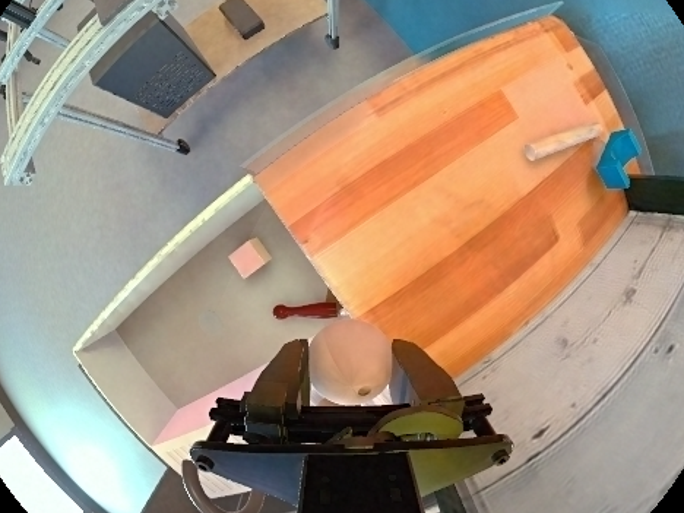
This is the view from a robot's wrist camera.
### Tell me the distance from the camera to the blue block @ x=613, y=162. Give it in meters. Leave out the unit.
0.165

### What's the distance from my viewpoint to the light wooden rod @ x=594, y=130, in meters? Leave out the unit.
0.181

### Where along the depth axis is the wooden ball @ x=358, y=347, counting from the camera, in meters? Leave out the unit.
0.110

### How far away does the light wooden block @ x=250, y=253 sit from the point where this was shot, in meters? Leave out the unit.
0.274

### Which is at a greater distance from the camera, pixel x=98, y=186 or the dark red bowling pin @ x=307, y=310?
pixel x=98, y=186

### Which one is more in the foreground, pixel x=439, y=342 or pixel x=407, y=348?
pixel x=407, y=348

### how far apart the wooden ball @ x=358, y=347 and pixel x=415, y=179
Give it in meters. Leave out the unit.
0.144

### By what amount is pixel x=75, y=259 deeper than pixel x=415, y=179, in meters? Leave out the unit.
0.546

